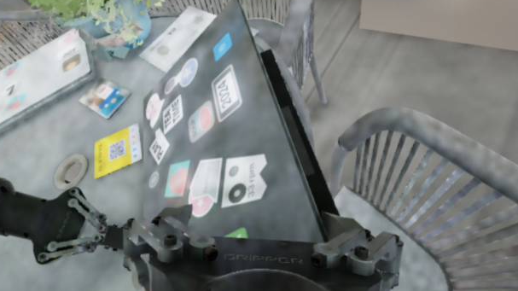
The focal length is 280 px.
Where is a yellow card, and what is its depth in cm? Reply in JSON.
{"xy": [119, 151], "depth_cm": 47.9}
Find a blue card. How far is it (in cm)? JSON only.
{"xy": [113, 96], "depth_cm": 55.7}
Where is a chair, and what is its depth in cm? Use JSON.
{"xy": [430, 290], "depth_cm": 51.8}
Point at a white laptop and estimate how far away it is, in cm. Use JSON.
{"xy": [47, 69], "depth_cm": 65.6}
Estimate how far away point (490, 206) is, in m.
0.907
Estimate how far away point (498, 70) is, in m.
1.113
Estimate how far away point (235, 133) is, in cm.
29.1
